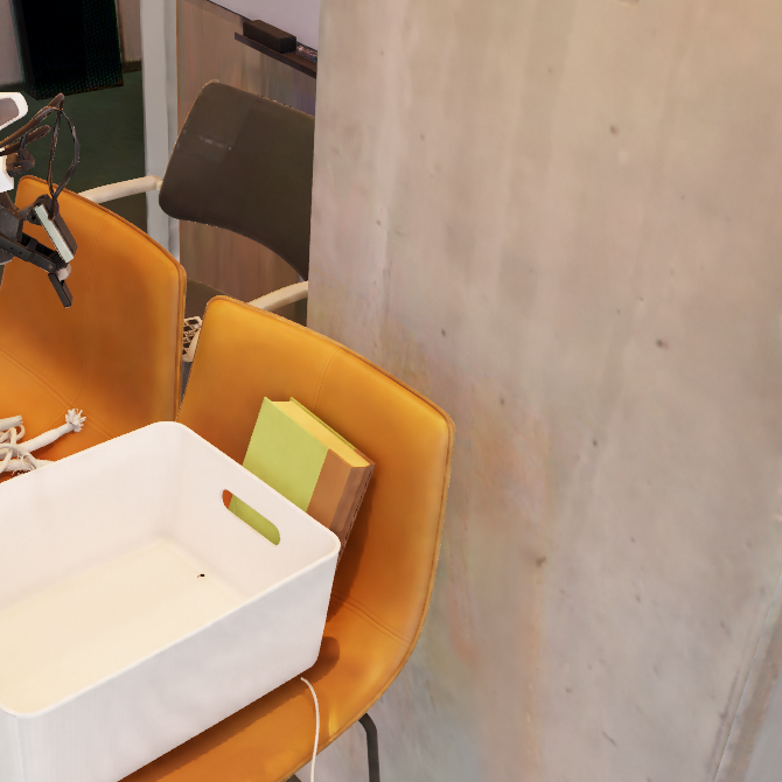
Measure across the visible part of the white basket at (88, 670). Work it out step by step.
Real size ≈ 32.5 cm
Edges: (31, 470), (189, 738)
Size in the image = √((189 - 31)² + (738 - 470)²) = 311 px
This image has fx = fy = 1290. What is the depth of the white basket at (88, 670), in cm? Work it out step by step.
Distance = focal length × real size / size in the image = 1290 × 32.5 / 311 = 134.8 cm
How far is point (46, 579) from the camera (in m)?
1.404
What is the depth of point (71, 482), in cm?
136.8
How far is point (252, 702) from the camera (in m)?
1.313
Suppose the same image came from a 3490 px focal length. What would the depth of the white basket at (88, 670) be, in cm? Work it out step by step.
Distance = focal length × real size / size in the image = 3490 × 32.5 / 311 = 364.7 cm
